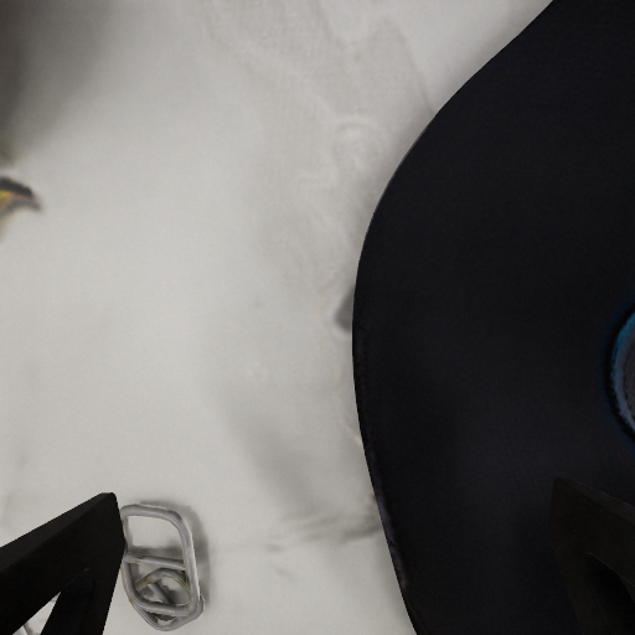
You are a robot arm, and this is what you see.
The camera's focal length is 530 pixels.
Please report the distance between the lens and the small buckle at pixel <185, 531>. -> 14.8 cm.
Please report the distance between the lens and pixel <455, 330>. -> 12.4 cm.
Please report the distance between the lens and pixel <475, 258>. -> 11.6 cm.
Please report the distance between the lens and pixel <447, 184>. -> 10.8 cm.
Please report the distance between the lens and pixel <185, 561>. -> 15.1 cm.
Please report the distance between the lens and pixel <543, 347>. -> 12.6 cm.
